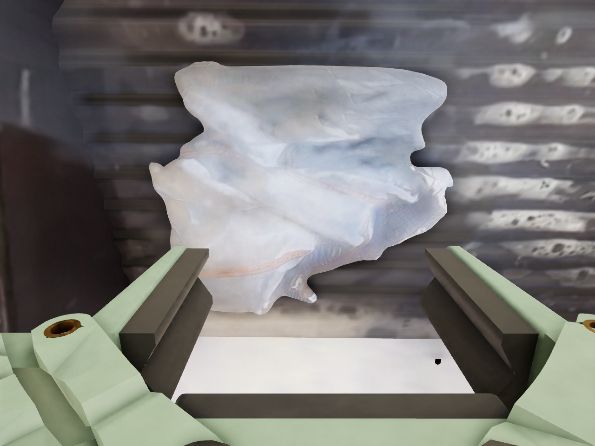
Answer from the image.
**Could you tell me how far apart the light blue cloth seen at [311, 130] and the spot at [199, 243] really are in centimeters? Answer in JSON.**
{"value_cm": 7.8}

**Could you tell me how far apart the spot at [209, 262] and the spot at [587, 22] really are in centimeters? Answer in JSON.**
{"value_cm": 21.8}

**Could you tell me how far apart the spot at [426, 47] and the spot at [392, 243] really are in centimeters? Answer in JSON.**
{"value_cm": 10.4}

**Could you tell me how far apart the spot at [354, 370] and the spot at [244, 140] really are in centimeters? Answer in JSON.**
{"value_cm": 18.7}

**Please report the distance between the lens and the light blue cloth seen at [311, 130]. (in centimeters) Answer in JSON.**
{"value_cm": 17.0}

**Tell me the distance between the camera and the spot at [354, 370]. (in centimeters) Answer in JSON.**
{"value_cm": 26.5}

